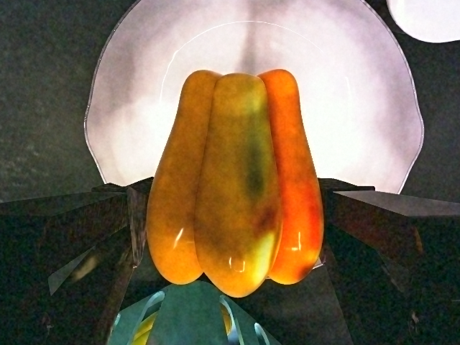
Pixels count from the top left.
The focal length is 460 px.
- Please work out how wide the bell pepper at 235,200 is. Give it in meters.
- Best guess: 0.043 m.
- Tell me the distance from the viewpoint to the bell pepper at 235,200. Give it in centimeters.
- I'd say 10.8 cm.
